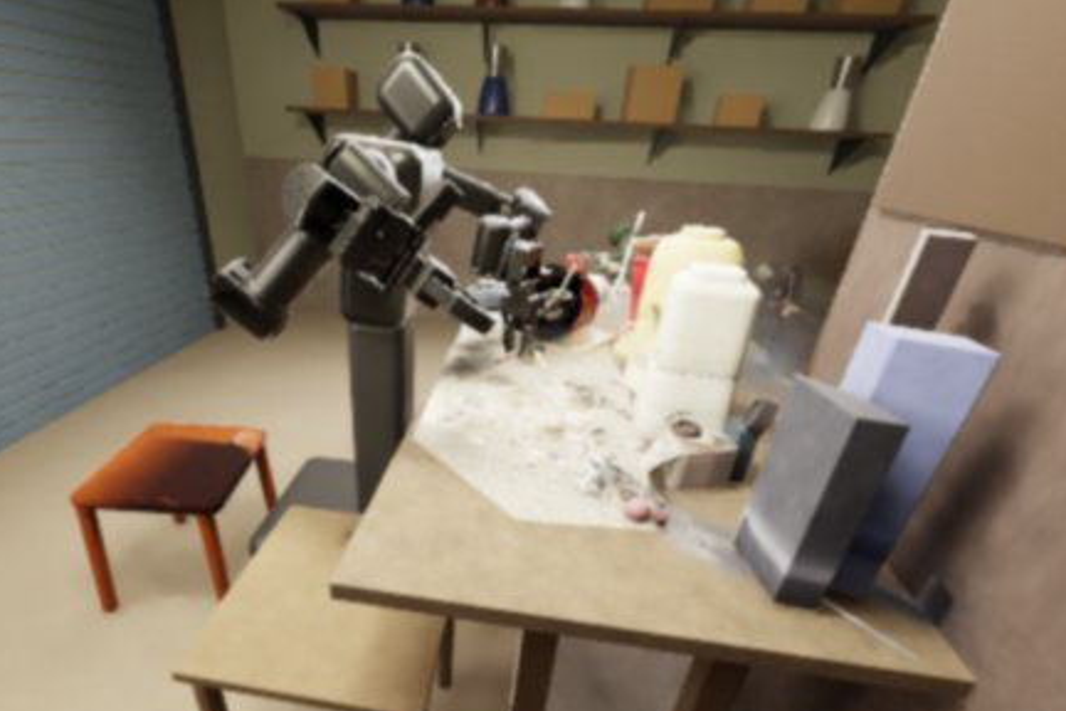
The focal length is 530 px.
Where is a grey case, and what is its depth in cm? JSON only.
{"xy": [822, 490], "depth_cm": 58.3}
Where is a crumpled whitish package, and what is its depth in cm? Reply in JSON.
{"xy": [692, 460], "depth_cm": 84.3}
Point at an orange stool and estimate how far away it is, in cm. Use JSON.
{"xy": [181, 475], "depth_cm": 142.4}
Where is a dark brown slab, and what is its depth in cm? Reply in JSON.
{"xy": [911, 302], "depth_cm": 60.7}
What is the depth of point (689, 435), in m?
0.877
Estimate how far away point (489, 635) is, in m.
1.497
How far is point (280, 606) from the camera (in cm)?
94.2
